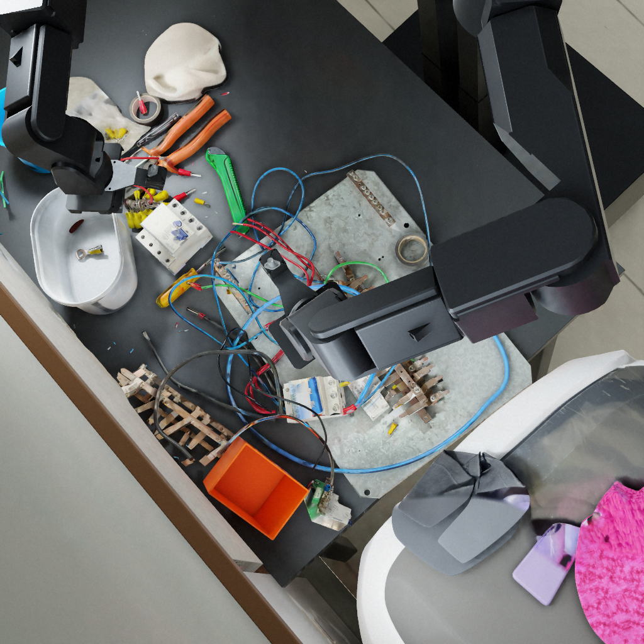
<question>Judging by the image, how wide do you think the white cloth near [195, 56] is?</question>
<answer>0.4 ft</answer>
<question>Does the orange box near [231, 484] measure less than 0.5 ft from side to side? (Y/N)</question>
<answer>Y</answer>
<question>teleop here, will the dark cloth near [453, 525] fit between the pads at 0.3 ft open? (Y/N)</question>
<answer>N</answer>
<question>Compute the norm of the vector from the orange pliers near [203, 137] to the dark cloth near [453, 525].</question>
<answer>2.4 ft</answer>
